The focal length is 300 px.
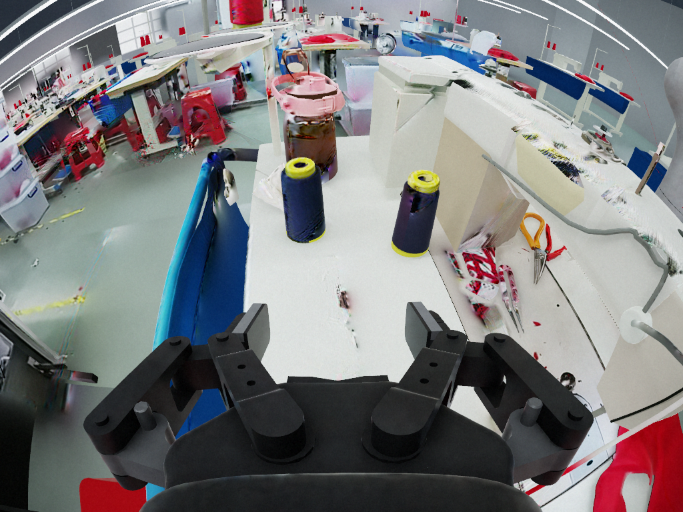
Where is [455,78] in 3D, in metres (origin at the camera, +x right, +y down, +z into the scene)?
(0.147, -0.230, 0.315)

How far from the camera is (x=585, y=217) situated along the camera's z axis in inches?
6.59

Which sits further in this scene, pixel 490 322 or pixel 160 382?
pixel 490 322

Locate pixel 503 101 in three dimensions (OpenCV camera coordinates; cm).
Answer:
(17.0, -16.2, 24.8)

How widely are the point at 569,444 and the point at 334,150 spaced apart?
0.48m

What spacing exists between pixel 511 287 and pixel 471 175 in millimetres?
151

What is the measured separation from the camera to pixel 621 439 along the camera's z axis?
0.11 meters

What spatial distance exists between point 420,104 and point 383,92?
0.253 ft

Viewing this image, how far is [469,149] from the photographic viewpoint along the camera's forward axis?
31.4cm

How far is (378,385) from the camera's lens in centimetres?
8.0

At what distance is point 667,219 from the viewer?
0.371 feet

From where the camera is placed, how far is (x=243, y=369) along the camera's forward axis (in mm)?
77

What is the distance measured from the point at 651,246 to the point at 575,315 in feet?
0.81

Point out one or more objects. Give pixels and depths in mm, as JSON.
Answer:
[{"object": "red white scrap", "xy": [484, 259], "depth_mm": 369}, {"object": "navy blue thread spool", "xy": [303, 215], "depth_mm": 357}, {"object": "red-orange scissors", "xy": [547, 257], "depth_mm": 372}, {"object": "yellow topped thread spool", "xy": [428, 183], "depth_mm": 304}]

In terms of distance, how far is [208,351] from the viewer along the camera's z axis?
10.3 centimetres

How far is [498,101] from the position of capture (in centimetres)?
25.3

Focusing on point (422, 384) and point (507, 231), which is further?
point (507, 231)

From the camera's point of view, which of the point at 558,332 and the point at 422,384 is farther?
the point at 558,332
